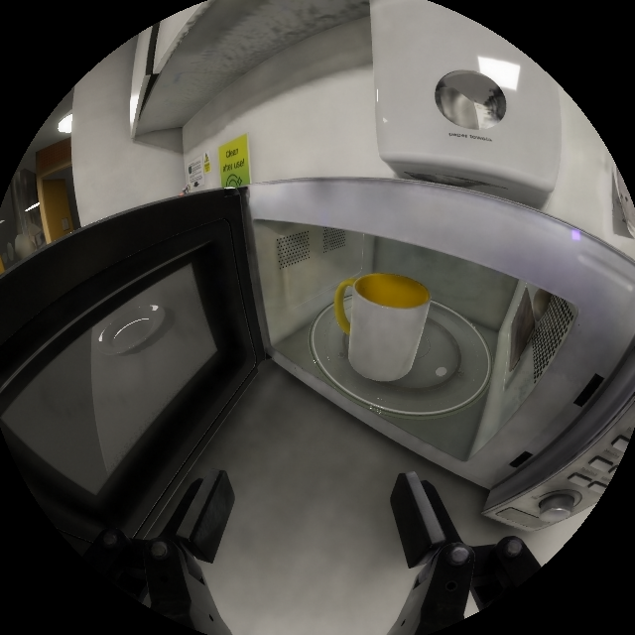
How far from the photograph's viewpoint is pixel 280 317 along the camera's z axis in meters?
0.312

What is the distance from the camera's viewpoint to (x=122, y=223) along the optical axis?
3.98 inches

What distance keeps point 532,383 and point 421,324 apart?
12.2 cm

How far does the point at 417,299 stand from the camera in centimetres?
24.5

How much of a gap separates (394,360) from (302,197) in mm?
177

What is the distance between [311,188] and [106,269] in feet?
0.506

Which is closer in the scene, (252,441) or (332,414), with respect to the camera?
(252,441)

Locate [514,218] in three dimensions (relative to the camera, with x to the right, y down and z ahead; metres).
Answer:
(0.098, -0.049, 0.078)

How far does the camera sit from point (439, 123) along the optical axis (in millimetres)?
165

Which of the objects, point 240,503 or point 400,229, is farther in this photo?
point 240,503

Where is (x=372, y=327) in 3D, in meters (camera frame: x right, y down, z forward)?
(0.052, 0.010, 0.214)

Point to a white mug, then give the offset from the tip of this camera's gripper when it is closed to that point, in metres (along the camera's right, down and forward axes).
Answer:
(396, 306), offset (0.100, -0.084, 0.191)

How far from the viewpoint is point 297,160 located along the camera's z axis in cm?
46.2

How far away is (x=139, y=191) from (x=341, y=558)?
1334mm

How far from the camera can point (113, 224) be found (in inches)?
3.74

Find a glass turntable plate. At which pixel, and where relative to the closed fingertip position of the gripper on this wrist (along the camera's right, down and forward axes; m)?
(441, 374), offset (0.153, -0.001, 0.164)

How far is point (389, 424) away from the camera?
0.213 meters

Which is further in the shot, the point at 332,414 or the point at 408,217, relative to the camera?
the point at 332,414

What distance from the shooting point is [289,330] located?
33.6cm
